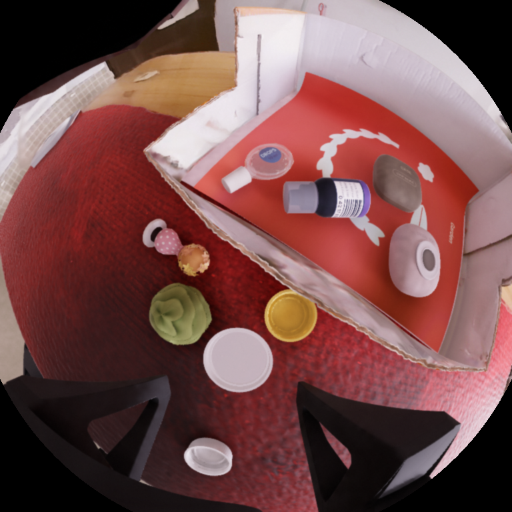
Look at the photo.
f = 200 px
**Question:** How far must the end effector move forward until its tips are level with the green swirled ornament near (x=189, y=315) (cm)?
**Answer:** 1.2 centimeters

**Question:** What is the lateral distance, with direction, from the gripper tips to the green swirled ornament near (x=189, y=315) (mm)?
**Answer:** left: 23 millimeters

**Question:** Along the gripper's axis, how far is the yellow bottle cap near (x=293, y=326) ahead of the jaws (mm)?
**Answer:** 35 millimeters

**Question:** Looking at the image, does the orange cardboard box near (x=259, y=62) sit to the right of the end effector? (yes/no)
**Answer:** yes

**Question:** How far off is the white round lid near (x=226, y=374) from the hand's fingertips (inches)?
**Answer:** 1.2 inches

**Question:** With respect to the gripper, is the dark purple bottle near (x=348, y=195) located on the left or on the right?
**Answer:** right

